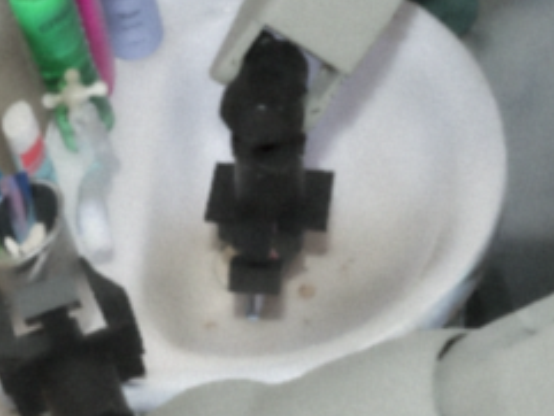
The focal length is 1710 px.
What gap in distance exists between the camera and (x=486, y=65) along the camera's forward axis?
2.159 m

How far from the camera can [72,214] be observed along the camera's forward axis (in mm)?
1465

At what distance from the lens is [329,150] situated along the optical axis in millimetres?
1620

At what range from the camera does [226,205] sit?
4.670ft

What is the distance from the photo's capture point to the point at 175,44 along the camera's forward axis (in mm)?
1588

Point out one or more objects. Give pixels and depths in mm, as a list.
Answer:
- white tap (97, 208): 1361 mm

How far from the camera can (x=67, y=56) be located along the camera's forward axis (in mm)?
1436

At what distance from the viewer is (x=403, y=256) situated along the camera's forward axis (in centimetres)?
150.4
